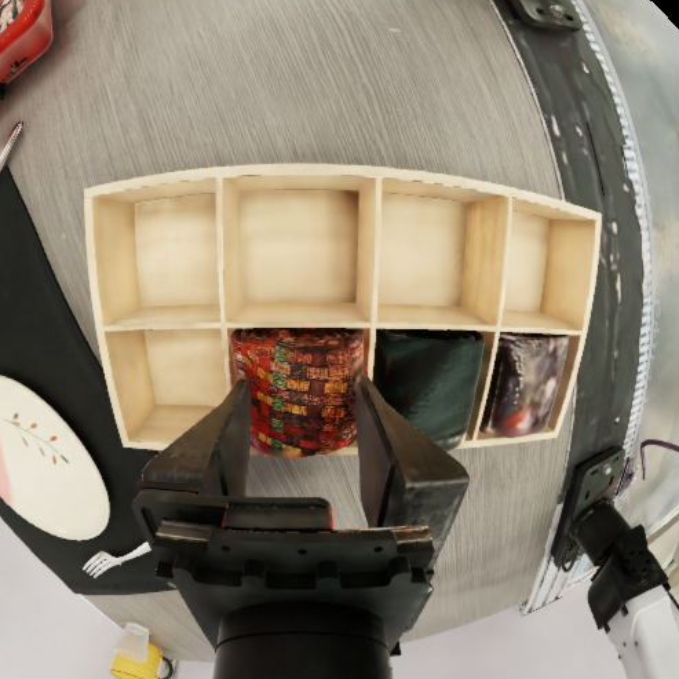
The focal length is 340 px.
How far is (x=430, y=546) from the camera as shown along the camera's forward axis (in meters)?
0.081

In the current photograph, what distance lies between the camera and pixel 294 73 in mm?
178

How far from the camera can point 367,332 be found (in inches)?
7.29

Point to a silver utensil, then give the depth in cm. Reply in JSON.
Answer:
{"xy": [8, 146], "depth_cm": 14.9}

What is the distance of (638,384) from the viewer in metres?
0.286

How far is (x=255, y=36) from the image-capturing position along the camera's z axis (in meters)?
0.165

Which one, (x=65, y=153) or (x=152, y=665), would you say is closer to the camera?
(x=65, y=153)

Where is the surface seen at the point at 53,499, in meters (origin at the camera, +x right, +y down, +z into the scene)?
(-0.306, 0.169, 0.246)

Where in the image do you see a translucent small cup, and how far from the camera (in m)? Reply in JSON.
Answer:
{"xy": [138, 650], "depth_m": 0.299}

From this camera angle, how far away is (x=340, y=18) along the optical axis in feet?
0.544

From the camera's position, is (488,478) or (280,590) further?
(488,478)

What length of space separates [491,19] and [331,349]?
289mm

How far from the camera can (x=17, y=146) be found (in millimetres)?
157

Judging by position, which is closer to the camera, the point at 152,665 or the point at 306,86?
the point at 306,86

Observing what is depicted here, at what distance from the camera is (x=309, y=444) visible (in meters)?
0.171

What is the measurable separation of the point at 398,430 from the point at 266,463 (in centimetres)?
17.4

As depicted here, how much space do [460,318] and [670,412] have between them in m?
0.417

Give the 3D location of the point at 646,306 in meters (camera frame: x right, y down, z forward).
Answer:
(0.322, -0.040, 0.257)

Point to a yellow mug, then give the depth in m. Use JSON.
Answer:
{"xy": [117, 668], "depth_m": 0.288}

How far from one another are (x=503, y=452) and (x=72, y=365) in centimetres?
38.5
